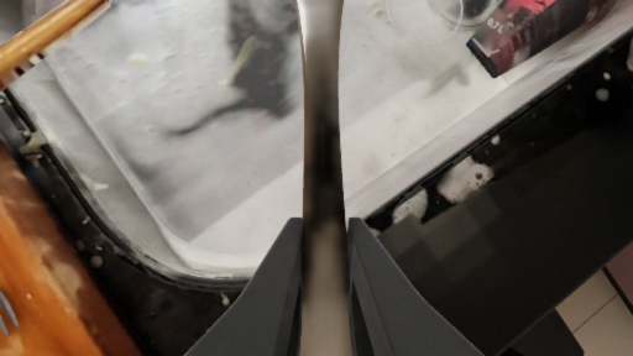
the wooden spoon at (68,24) camera distance (centimeters) ... 17.2
depth of the fork at (3,303) (centimeters) ... 16.4
more distant of the surface at (370,354) / the surface at (218,66) ... surface at (218,66)
